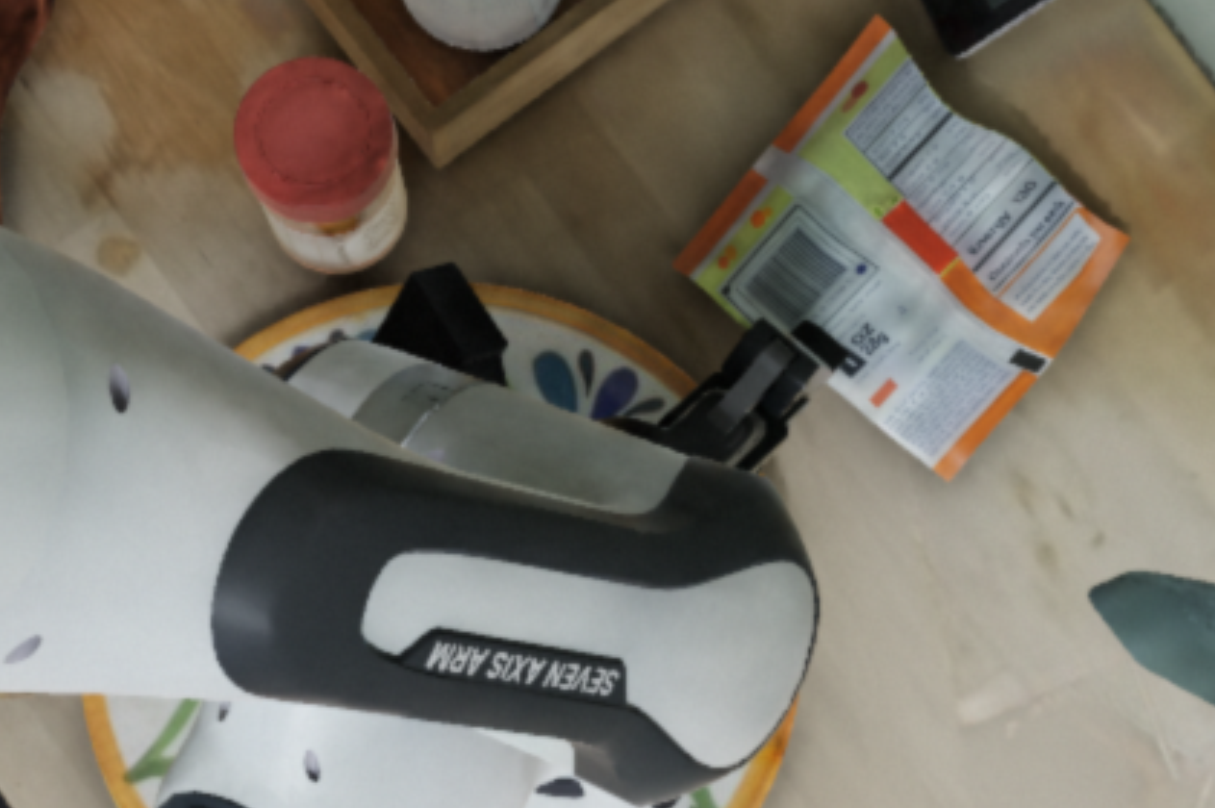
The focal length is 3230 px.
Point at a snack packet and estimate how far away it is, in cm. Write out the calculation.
Location: (924, 232)
Edge pixels: (774, 140), (1047, 364)
Size in pixels = √((1047 - 774)² + (364 - 140)²) = 353 px
Actual size ≈ 13.3 cm
Depth = focal length × actual size / size in pixels = 3230 × 13.3 / 353 = 121.7 cm
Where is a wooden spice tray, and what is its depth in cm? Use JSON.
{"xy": [457, 108], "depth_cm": 118.8}
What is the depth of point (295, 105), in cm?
111.9
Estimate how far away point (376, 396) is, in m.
0.918
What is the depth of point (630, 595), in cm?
84.1
